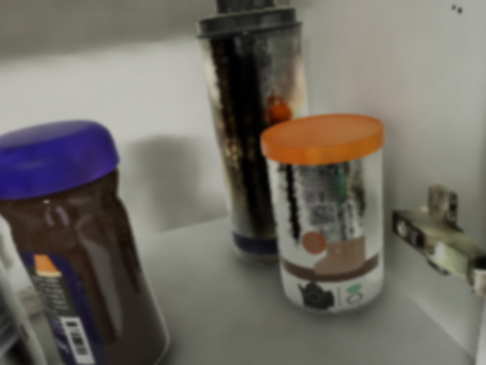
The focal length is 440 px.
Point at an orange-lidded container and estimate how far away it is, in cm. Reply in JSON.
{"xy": [333, 197], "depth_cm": 25.1}
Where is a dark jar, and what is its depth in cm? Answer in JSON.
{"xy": [77, 244], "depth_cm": 21.2}
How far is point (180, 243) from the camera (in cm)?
40.8
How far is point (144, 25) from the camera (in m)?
0.358
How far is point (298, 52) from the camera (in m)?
0.300
